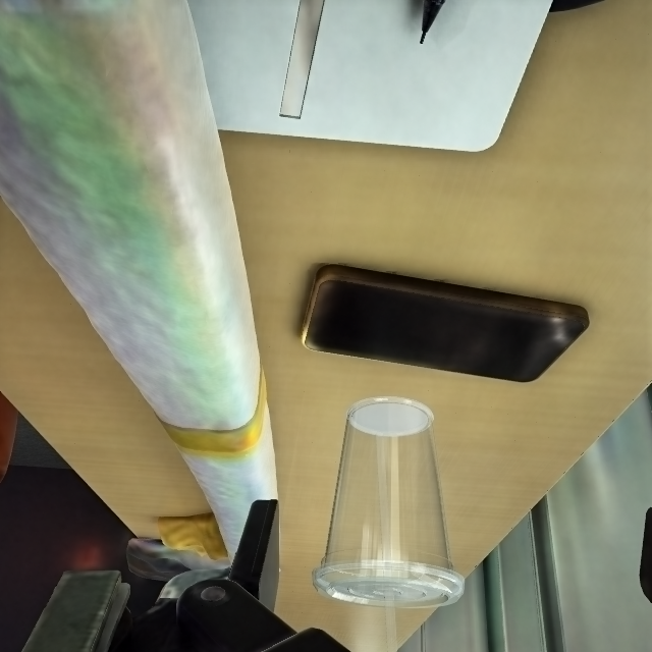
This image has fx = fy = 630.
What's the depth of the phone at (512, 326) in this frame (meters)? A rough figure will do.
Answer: ~0.34 meters.
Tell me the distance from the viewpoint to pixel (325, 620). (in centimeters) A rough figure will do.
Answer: ~135 centimeters.
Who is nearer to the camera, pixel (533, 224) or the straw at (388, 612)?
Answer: Pixel (533, 224).
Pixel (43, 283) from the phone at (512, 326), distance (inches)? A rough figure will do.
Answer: ~10 inches.
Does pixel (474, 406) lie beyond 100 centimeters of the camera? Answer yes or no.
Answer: No.
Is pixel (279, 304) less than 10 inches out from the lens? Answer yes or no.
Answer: No.
